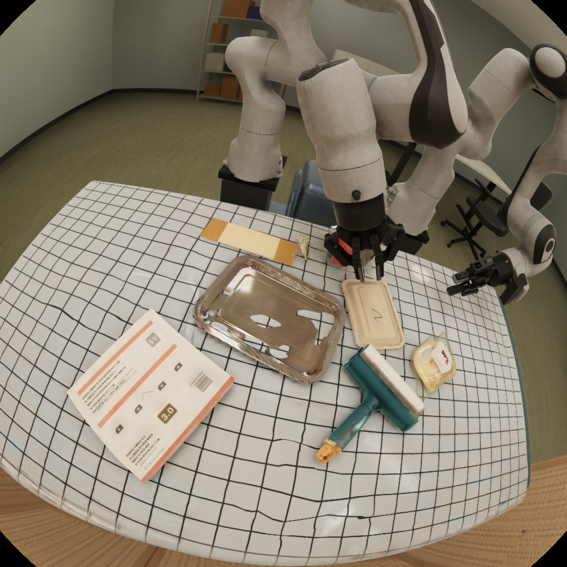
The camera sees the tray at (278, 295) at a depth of 19.4 inches.
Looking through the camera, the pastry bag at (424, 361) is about 17.0 inches away.
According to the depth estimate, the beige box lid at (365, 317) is 19.8 inches from the camera.
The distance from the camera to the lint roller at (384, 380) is 15.3 inches.
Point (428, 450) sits 14.2 inches from the camera.
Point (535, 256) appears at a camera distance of 15.9 inches.
